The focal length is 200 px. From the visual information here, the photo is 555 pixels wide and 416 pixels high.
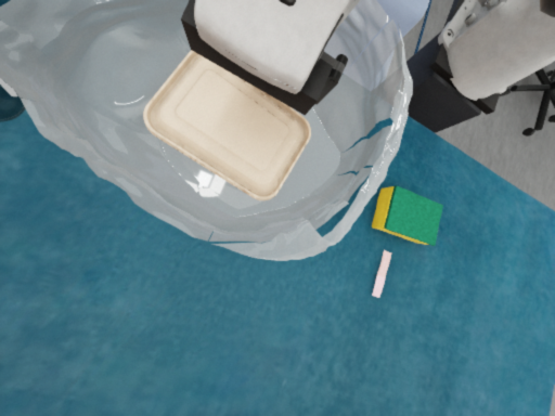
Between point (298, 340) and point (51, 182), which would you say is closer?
point (51, 182)

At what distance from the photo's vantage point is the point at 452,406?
0.358m

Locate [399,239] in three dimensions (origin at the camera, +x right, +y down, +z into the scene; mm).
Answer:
(211, 55, 346)

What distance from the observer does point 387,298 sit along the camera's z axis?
0.334 m

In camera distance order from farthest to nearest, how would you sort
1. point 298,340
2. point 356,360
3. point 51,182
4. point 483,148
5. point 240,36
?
point 483,148
point 356,360
point 298,340
point 51,182
point 240,36

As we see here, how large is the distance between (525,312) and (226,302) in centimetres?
61.4

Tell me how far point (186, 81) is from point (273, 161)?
13.1 centimetres

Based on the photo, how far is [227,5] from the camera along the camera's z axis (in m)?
0.093

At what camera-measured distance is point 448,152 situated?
1.263ft

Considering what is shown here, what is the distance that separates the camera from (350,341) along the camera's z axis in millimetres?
313

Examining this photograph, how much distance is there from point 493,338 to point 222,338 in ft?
1.702

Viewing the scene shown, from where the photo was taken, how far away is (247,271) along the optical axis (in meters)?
0.278

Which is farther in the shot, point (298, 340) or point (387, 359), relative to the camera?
point (387, 359)

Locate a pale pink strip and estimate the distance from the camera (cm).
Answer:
[384, 259], 33.2 cm

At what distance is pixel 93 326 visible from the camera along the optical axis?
0.755 ft

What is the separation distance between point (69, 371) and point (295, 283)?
27.6 centimetres

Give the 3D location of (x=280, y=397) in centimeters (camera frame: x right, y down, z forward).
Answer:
(0.4, 26.5, 28.1)

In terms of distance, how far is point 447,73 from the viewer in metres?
0.381
